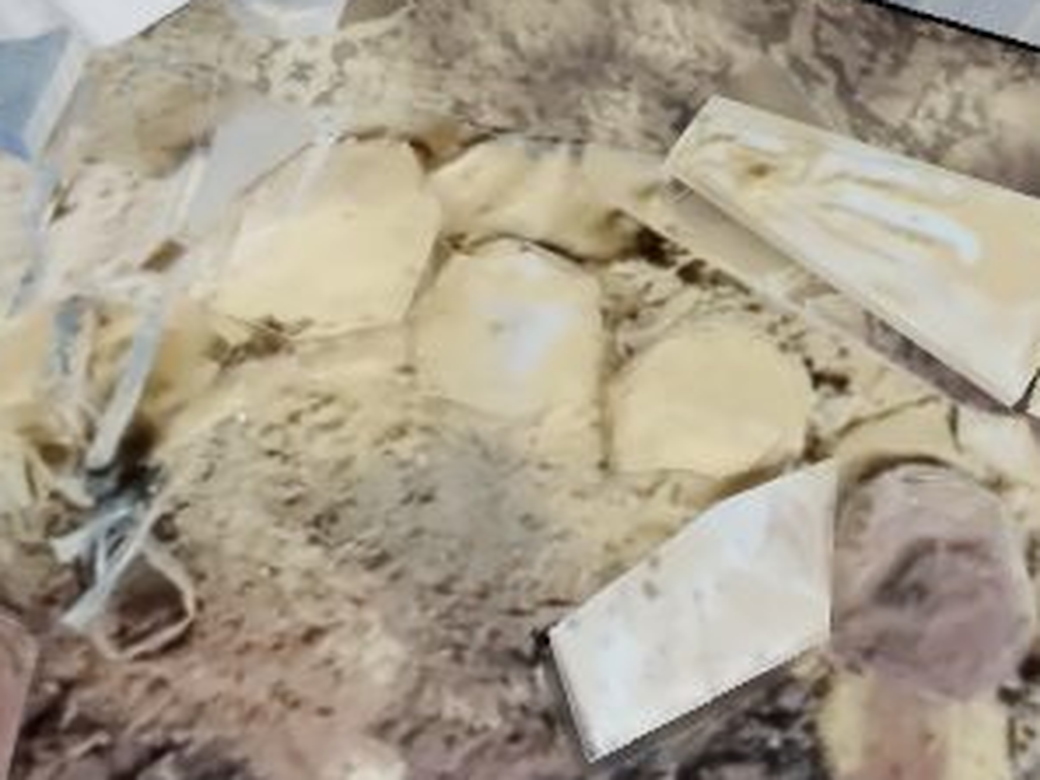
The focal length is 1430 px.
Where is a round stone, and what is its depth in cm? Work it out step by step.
Pixel: (509, 341)
Edges: (413, 325), (601, 325)
Span in the image = 601 - 413 = 188 px
Actual span ≈ 9.2 cm
Distance = focal length * actual span / span in the image = 1430 * 9.2 / 188 = 70.0 cm
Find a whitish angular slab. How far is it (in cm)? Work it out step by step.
Pixel: (768, 578)
Edges: (564, 680), (833, 539)
Span in the image = sqrt((833 - 564)^2 + (680 - 539)^2) = 304 px
Actual span ≈ 14.1 cm
Distance = focal length * actual span / span in the image = 1430 * 14.1 / 304 = 66.3 cm
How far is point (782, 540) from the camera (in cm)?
64.4
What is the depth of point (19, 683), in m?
0.619
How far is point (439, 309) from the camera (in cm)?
69.7
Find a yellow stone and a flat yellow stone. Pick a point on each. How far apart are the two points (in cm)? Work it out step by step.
Yellow stone: at (705, 393), depth ≈ 67.4 cm
Flat yellow stone: at (348, 271), depth ≈ 69.5 cm
Offset across the image ≈ 18.1 cm
Depth offset = 69.5 - 67.4 = 2.1 cm
Distance = sqrt(offset across the image^2 + depth offset^2) = sqrt(18.1^2 + 2.1^2) = 18.2 cm
